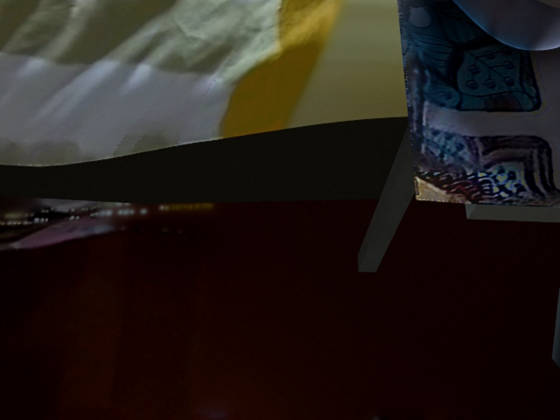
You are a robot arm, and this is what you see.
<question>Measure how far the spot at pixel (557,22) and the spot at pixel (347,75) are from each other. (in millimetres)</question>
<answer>I'd say 360 millimeters.</answer>
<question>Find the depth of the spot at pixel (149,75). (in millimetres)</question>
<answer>Its depth is about 607 millimeters.</answer>
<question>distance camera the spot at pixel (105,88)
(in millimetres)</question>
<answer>Roughly 618 millimeters from the viewpoint.</answer>
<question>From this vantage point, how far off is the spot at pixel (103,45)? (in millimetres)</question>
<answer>It's roughly 582 millimeters from the lens.</answer>
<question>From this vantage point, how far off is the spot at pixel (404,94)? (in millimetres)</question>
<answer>Depth: 658 millimeters.</answer>
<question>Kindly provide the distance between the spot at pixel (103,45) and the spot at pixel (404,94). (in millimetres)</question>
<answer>roughly 330 millimeters</answer>
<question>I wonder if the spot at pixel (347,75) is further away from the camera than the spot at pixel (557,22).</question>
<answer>Yes.</answer>
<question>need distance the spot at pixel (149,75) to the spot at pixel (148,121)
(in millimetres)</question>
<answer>About 71 millimeters apart.</answer>
